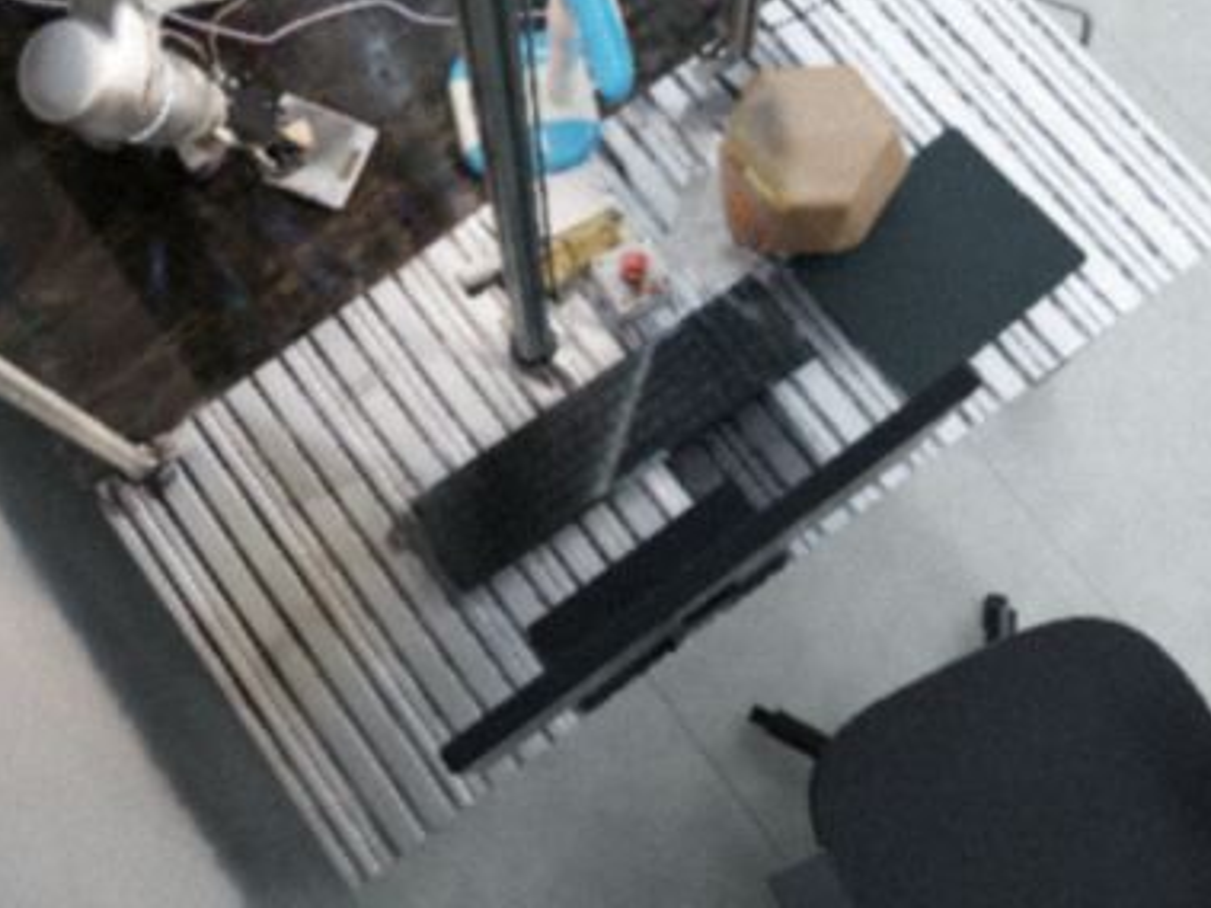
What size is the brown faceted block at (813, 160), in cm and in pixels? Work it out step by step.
Physical size ≈ 20.0 cm
Edge pixels: (813, 67), (813, 252)
Apparent size = 252 − 67 = 185 px
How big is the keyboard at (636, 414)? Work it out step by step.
Physical size ≈ 45.6 cm
Edge pixels: (434, 549), (783, 316)
Apparent size = √((783 − 434)² + (549 − 316)²) = 420 px
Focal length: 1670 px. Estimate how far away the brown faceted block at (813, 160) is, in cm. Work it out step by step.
Distance = focal length × physical size / apparent size = 1670 × 20.0 / 185 = 180.5 cm
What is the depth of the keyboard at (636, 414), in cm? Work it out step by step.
Distance = focal length × physical size / apparent size = 1670 × 45.6 / 420 = 181.3 cm
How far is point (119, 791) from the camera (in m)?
1.646
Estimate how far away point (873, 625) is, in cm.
246.0
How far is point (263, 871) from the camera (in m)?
1.995
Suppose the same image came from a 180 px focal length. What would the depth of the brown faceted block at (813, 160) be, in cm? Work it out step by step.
Distance = focal length × physical size / apparent size = 180 × 20.0 / 185 = 19.5 cm
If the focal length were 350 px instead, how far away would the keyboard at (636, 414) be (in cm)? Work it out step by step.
Distance = focal length × physical size / apparent size = 350 × 45.6 / 420 = 38.0 cm
